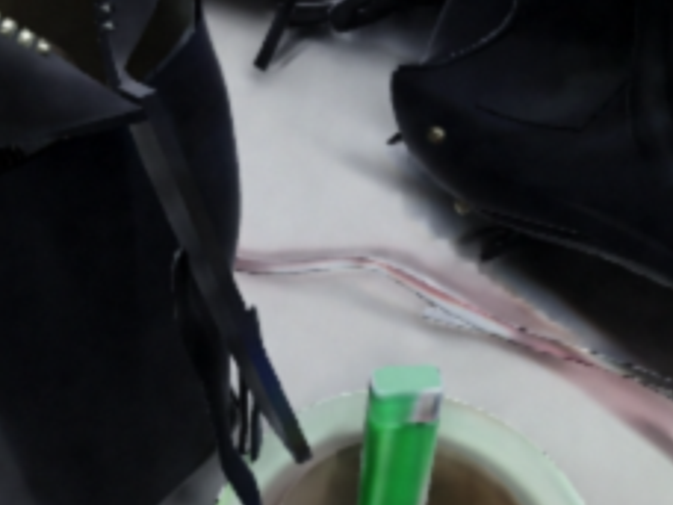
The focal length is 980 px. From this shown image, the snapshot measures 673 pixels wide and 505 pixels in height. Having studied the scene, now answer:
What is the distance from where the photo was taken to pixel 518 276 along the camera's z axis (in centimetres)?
39.9

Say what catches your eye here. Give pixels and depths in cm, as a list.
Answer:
- thin pinkish strip [461,311]: 37.9 cm
- black handbag [60,255]: 20.2 cm
- green lighter [408,476]: 28.6 cm

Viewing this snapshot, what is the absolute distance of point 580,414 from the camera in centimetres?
36.2

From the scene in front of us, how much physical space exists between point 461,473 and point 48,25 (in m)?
0.183

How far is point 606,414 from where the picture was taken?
36.3 cm

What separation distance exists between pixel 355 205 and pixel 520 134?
8.6 centimetres

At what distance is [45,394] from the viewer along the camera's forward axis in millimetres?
225

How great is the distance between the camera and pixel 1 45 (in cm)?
16.6

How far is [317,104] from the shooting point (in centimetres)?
45.1

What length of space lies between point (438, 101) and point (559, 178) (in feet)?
0.191

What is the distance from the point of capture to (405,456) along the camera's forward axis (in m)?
0.279

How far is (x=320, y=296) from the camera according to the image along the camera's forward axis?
386 mm

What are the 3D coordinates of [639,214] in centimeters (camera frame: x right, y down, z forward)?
(10.2, -1.3, 33.9)

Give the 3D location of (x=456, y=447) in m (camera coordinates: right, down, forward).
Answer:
(0.035, 0.058, 0.293)
